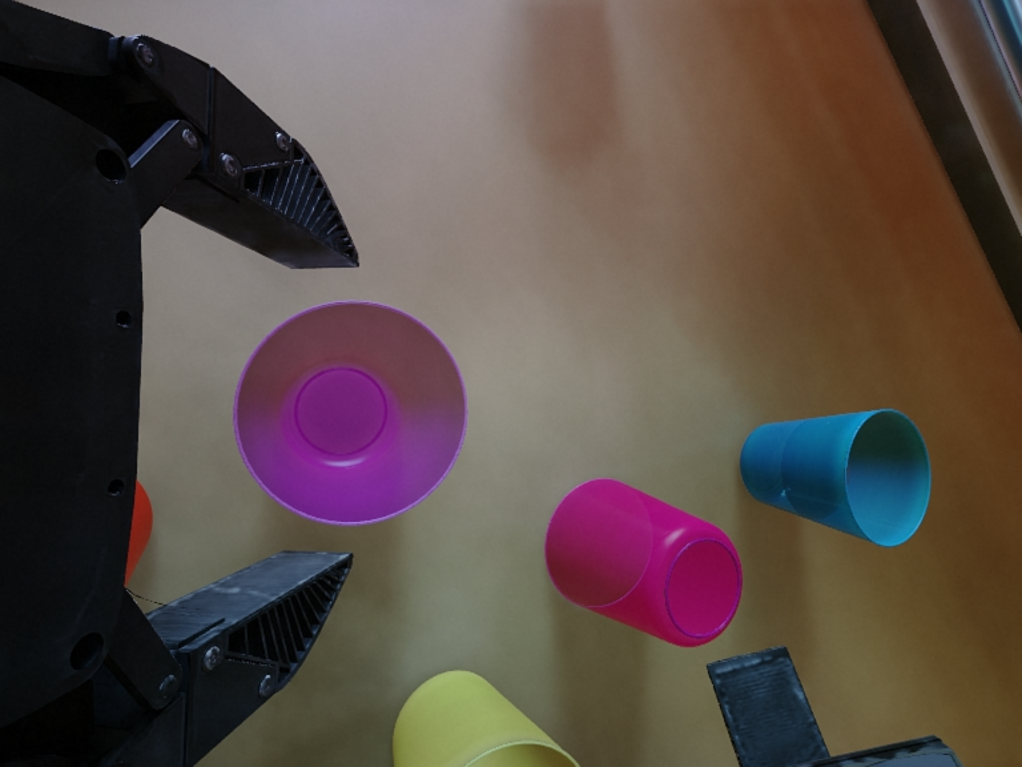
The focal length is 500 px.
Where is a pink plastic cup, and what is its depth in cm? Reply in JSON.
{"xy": [620, 550], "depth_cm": 23.9}
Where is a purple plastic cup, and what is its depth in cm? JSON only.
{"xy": [336, 401], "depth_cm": 24.8}
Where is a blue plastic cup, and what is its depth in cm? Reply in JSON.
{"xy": [873, 480], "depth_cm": 32.3}
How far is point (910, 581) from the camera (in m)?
0.421
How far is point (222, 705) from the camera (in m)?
0.110
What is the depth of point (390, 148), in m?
0.267
